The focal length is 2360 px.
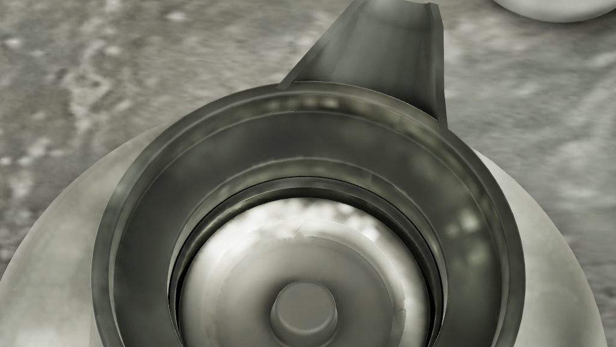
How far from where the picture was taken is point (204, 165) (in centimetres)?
55.1

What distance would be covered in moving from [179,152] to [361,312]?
0.058 meters

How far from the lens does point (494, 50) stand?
0.749m

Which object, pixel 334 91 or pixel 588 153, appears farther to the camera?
pixel 588 153

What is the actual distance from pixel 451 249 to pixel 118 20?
229 mm

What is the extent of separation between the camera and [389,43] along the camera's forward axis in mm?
578

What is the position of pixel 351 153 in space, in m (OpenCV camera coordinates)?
(0.010, -0.005, 0.555)

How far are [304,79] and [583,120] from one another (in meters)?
0.202

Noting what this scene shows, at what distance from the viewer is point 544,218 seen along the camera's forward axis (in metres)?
0.611

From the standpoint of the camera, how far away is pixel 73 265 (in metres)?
0.584

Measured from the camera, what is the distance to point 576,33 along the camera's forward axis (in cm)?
75.3

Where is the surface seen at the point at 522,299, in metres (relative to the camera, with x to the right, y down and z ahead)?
(0.049, 0.029, 0.533)

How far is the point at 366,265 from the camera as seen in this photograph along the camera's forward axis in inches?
22.29

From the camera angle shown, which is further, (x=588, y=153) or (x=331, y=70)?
(x=588, y=153)

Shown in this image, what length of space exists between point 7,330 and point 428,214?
113 millimetres

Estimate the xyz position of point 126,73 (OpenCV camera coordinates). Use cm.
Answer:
(-5.7, -3.1, 73.7)

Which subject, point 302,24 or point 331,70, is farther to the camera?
point 302,24

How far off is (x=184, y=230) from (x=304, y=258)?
0.035m

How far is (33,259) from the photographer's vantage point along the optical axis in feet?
1.947

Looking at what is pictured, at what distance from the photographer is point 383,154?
55.5 centimetres

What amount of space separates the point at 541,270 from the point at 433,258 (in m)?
0.050
